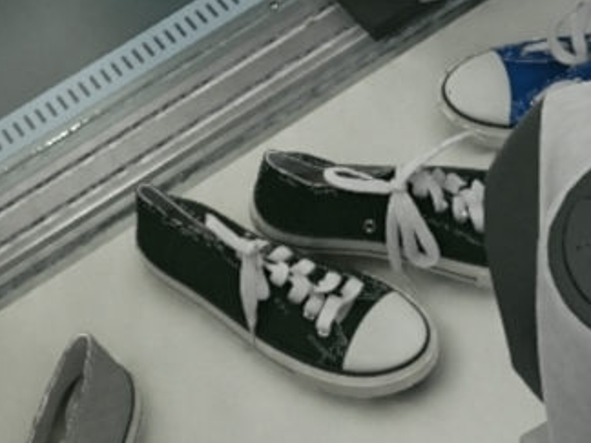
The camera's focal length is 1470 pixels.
Can you tell how far the surface at <159, 148> is from the camera? roughly 1210 mm
Can you tell how far the black shoe at <269, 298> is from the camera? roughly 1064 mm
Can you tell how far the surface at <194, 210> is from the camera? roughly 1106 mm
Can you tell how far the surface at <112, 442> is from the camera? roughly 1036 mm
Can you tell how far the surface at <447, 72> is from the camera? roughly 1167 mm
Can you tell how far the surface at <445, 329> is from the camera? roughly 1088 mm
How far would I have to move to get from the black shoe at <269, 298> to the surface at <159, 148> in a straight line? roughly 208 mm
What's the range from the camera to the surface at <349, 312>? roughly 1058 mm
